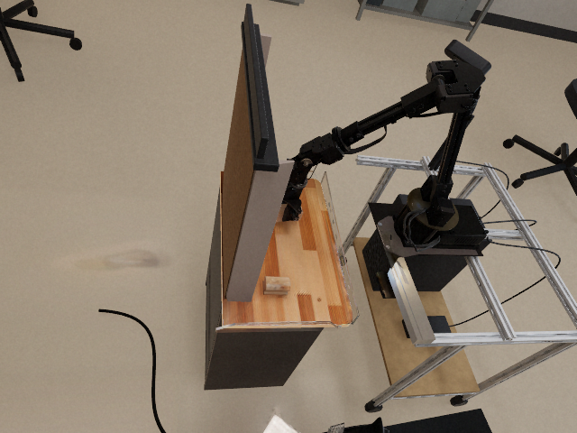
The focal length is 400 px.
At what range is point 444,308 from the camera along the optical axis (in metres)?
1.319

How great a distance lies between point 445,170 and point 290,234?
34.8 cm

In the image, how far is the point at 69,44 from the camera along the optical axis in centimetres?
199.8

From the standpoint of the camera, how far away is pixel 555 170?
2.146 metres

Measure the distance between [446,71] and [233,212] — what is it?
413 mm

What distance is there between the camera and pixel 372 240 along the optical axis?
130.7cm

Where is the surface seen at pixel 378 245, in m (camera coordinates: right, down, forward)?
(0.285, 0.093, 1.267)

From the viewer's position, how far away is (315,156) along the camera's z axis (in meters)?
0.734

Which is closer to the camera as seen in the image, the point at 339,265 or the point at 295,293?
the point at 295,293

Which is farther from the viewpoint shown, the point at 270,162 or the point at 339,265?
the point at 339,265

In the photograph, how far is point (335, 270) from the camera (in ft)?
2.811

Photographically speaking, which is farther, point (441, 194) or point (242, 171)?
point (441, 194)

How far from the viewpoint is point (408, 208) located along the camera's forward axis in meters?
0.845

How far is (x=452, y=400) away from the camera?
4.172 ft

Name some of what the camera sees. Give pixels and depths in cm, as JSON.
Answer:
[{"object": "natural wood block", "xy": [279, 288], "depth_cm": 76.4}]

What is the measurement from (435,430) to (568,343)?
433mm

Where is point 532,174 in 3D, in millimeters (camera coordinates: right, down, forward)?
(1282, -220, 2094)

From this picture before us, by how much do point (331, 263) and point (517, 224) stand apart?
0.568 m
